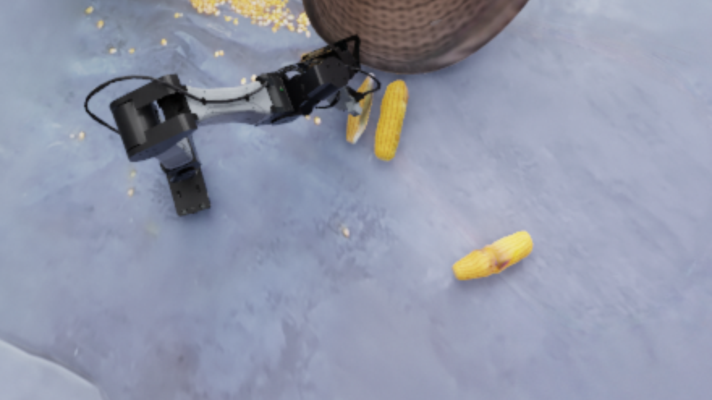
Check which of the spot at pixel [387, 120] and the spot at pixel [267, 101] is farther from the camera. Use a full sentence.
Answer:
In terms of distance to the camera, between the spot at pixel [387, 120] and the spot at pixel [267, 101] the larger belongs to the spot at pixel [387, 120].
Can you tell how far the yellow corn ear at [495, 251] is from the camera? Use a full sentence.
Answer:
Seen from the camera, the yellow corn ear at [495, 251] lies at a depth of 1.50 meters.
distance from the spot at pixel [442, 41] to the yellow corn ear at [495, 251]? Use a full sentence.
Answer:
The spot at pixel [442, 41] and the yellow corn ear at [495, 251] are 0.44 meters apart.
